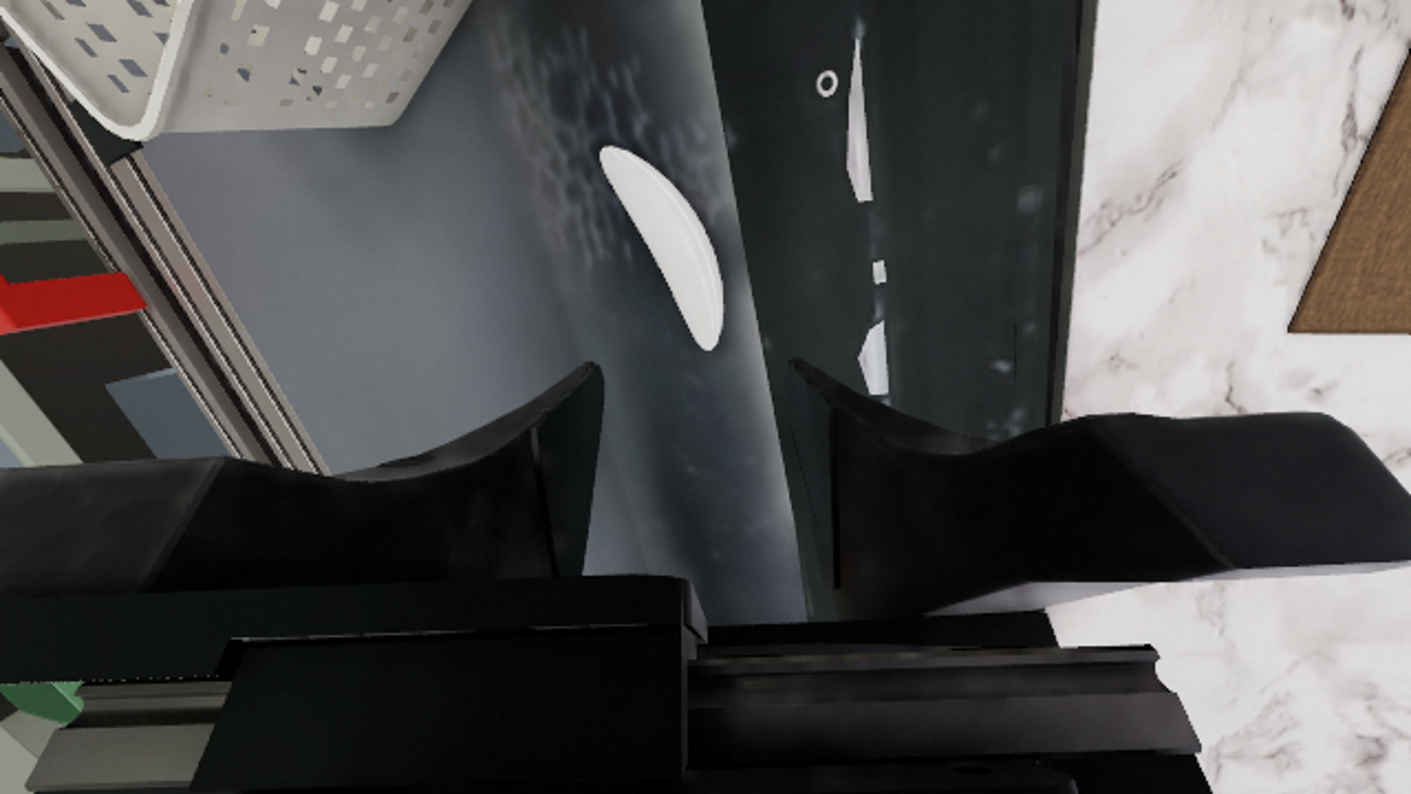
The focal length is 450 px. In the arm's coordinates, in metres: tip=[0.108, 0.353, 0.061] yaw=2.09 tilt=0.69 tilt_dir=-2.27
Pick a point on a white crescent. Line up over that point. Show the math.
White crescent: pixel (638, 192)
Spot straight below the gripper: (753, 291)
Offset right in the image ≈ -0.055 m
Offset up in the image ≈ 0.050 m
Image right, in the arm's axes = (cos(yaw), sin(yaw)) = (cos(2.09), sin(2.09)) = (-0.496, 0.868)
Image up, in the arm's axes = (-sin(yaw), cos(yaw)) = (-0.868, -0.496)
Move = offset right × image right + offset up × image up = -0.055 × (-0.496, 0.868) + 0.050 × (-0.868, -0.496) = (-0.016, -0.073) m
Target = tip + move = (0.108, 0.353) + (-0.016, -0.073) = (0.092, 0.280) m
Distance to move = √((-0.016)² + (-0.073)²) = 0.075 m
Lined up already (within 0.02 m)? 0.075 ≥ 0.02, so no
